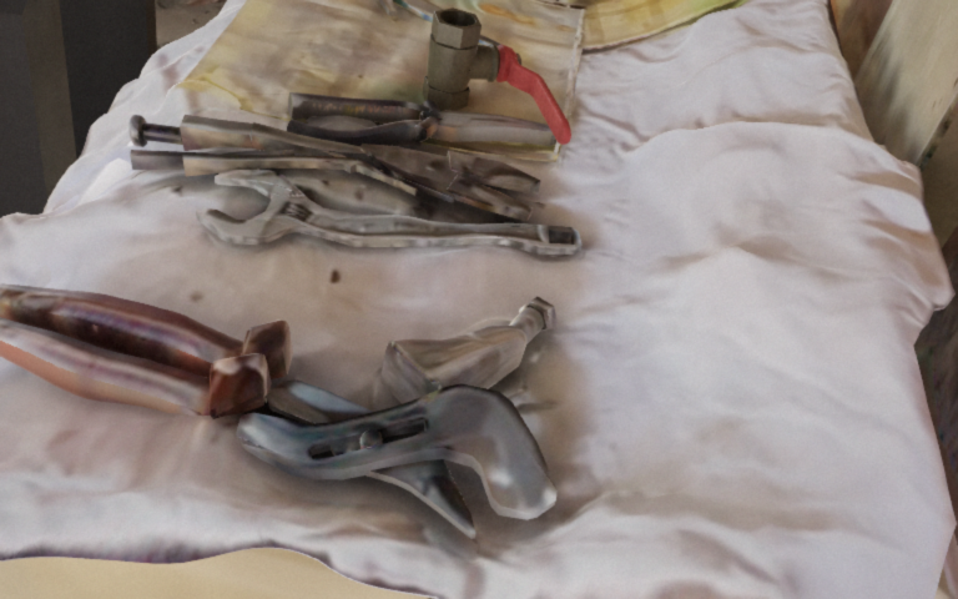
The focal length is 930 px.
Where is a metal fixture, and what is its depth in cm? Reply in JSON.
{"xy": [401, 366], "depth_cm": 37.3}
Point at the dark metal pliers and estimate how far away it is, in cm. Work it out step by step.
Pixel: (435, 175)
Endpoints: (130, 137), (538, 191)
Size in pixels = √((538 − 130)² + (191 − 137)²) = 412 px
Actual size ≈ 21.7 cm
Distance from the camera = focal length × actual size / size in pixels = 930 × 21.7 / 412 = 49.0 cm
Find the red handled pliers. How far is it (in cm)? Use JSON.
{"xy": [86, 328], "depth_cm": 37.1}
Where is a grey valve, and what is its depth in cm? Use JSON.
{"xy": [454, 40], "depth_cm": 53.8}
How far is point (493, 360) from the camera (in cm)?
38.0
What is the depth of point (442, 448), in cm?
33.9
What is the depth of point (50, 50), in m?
0.827
